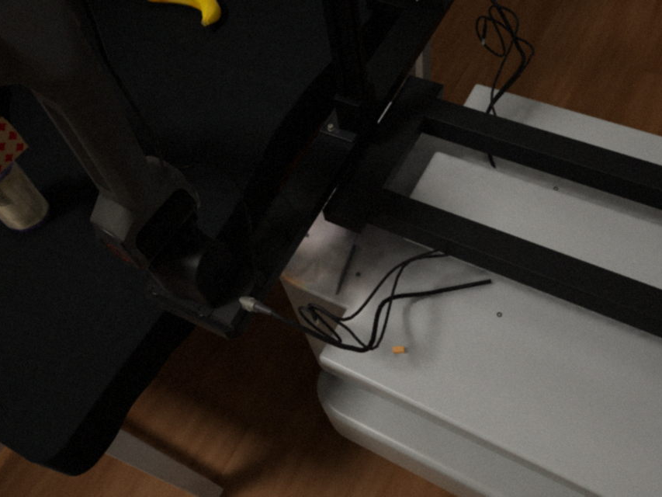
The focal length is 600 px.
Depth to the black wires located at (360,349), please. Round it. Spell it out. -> Seventy-three centimetres.
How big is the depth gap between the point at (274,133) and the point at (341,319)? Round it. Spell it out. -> Twenty-four centimetres.
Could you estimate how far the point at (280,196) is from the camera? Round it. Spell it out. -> Eighty centimetres.
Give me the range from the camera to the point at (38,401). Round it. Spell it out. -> Seventy-five centimetres.
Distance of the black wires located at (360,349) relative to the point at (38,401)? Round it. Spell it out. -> Forty centimetres.
